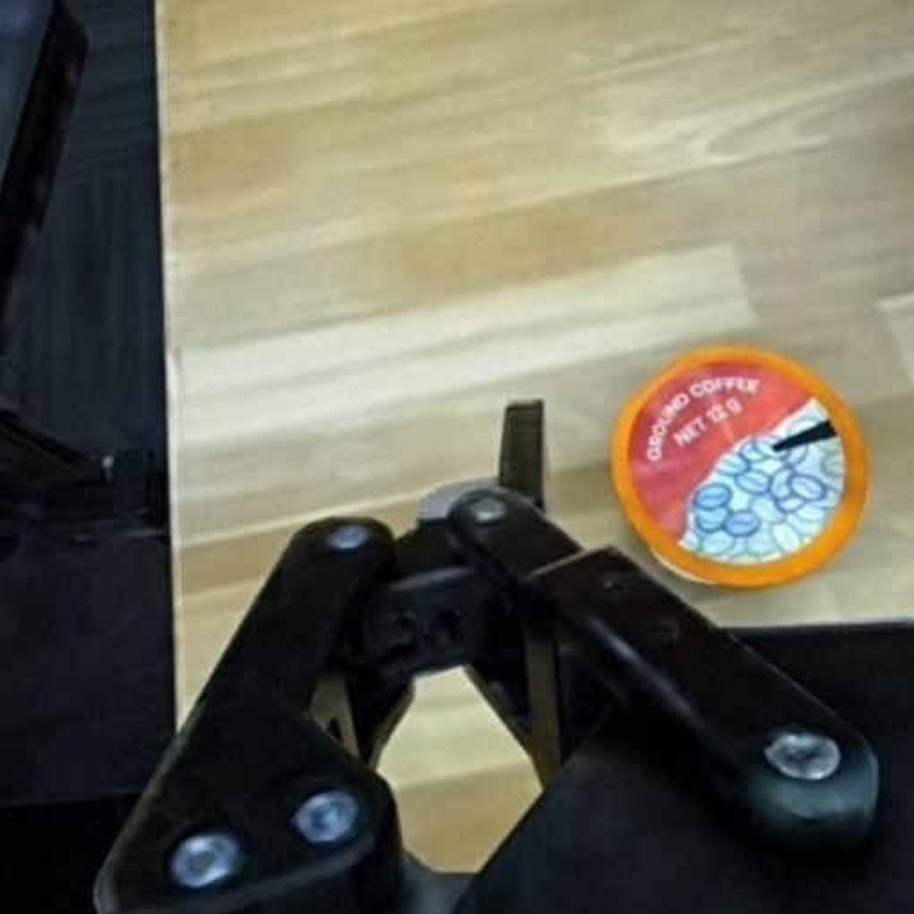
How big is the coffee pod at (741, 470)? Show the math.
Physical span ≈ 5.0 cm
Opposite edges: (662, 371), (818, 566)
Span in pixels = √((818 − 662)² + (566 − 371)²) = 250 px
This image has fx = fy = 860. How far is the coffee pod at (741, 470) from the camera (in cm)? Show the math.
Distance from the camera = focal length × physical span / span in pixels = 860 × 5.0 / 250 = 17.2 cm
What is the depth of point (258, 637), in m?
0.10
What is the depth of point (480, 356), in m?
0.24
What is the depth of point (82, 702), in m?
0.93
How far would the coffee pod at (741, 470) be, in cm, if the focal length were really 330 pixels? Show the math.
Distance from the camera = focal length × physical span / span in pixels = 330 × 5.0 / 250 = 6.6 cm
